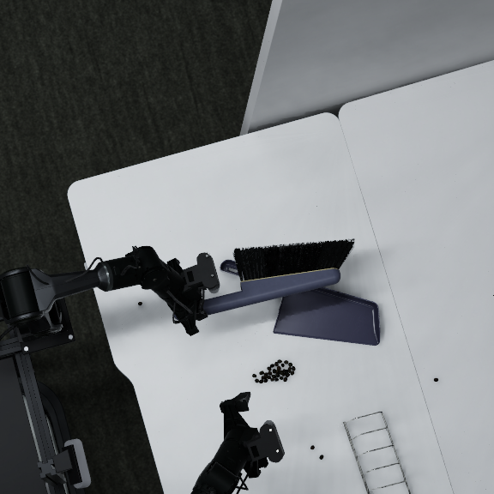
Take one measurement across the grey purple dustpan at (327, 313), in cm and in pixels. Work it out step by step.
True size ≈ 20.9 cm
Edge pixels: (279, 308), (379, 320)
Size in pixels = sqrt((379 - 279)^2 + (320 - 308)^2) = 101 px
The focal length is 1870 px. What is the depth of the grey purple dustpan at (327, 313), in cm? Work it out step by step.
Depth = focal length * true size / size in pixels = 1870 * 20.9 / 101 = 387.0 cm
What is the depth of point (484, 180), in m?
3.96
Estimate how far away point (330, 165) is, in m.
3.96
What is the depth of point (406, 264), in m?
3.93
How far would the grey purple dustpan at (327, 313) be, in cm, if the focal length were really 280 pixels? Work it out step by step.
Depth = focal length * true size / size in pixels = 280 * 20.9 / 101 = 57.9 cm
